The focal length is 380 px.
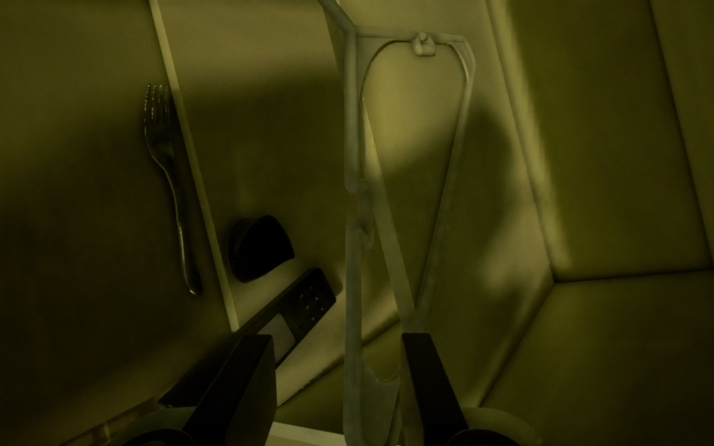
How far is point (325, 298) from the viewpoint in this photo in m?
0.41

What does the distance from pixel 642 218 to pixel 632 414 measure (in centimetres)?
33.7

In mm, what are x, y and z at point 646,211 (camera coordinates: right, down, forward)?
(361, -14, 479)

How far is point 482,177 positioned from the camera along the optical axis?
386 mm

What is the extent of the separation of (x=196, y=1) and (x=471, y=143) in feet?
1.00

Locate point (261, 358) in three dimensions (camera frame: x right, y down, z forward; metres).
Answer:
(-0.021, 0.029, 0.083)

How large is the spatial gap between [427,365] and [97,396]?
0.923ft

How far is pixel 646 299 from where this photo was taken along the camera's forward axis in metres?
0.41

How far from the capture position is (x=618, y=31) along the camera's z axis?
46.9cm

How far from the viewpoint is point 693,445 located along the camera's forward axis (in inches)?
7.82

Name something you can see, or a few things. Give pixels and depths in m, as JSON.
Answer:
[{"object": "fork", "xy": [157, 147], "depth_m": 0.328}, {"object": "white clothes hanger", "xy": [371, 405], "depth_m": 0.181}]

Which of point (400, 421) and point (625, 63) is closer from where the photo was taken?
point (400, 421)

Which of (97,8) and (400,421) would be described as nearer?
(400,421)

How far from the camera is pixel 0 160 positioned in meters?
0.25

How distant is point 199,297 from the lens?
336 mm

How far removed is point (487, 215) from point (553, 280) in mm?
245

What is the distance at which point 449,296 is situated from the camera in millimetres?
276

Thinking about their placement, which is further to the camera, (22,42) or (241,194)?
(241,194)
